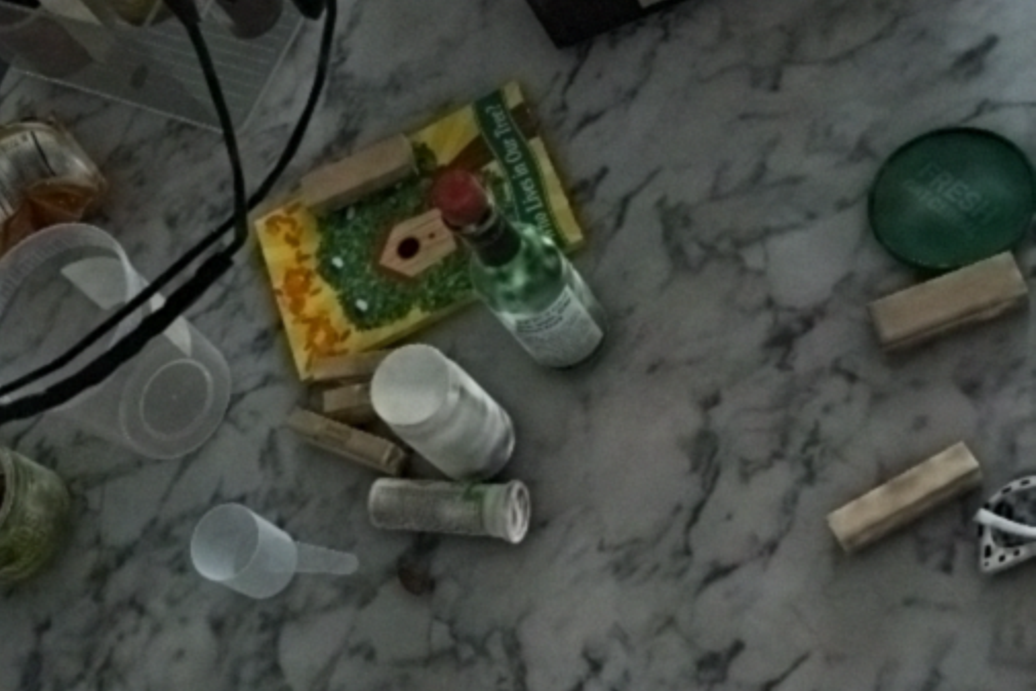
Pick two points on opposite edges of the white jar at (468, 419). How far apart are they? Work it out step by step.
Actual span: about 4.9 cm
Edges: (432, 463), (489, 395)
Span in pixels = sqrt((489 - 432)^2 + (463 - 395)^2) = 89 px
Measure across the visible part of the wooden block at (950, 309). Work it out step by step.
Actual span: about 2.9 cm
Edges: (938, 276), (958, 330)
Span in pixels = sqrt((958 - 938)^2 + (330 - 276)^2) = 58 px
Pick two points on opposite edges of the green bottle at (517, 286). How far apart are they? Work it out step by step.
Actual span: about 4.7 cm
Edges: (490, 308), (561, 252)
Span in pixels = sqrt((561 - 490)^2 + (308 - 252)^2) = 90 px
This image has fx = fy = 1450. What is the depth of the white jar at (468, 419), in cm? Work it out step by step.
Depth = focal length * actual span / span in pixels = 1450 * 4.9 / 89 = 79.8 cm
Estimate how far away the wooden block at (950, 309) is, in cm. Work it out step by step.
Depth = focal length * actual span / span in pixels = 1450 * 2.9 / 58 = 72.5 cm
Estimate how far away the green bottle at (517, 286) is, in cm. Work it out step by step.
Depth = focal length * actual span / span in pixels = 1450 * 4.7 / 90 = 75.7 cm
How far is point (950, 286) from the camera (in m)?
0.740
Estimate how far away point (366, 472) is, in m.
0.870
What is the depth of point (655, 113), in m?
0.871
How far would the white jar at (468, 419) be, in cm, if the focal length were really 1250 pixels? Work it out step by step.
Depth = focal length * actual span / span in pixels = 1250 * 4.9 / 89 = 68.8 cm
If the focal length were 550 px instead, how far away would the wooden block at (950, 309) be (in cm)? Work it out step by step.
Depth = focal length * actual span / span in pixels = 550 * 2.9 / 58 = 27.5 cm
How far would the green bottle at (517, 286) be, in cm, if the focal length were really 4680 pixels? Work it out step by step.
Depth = focal length * actual span / span in pixels = 4680 * 4.7 / 90 = 244.4 cm
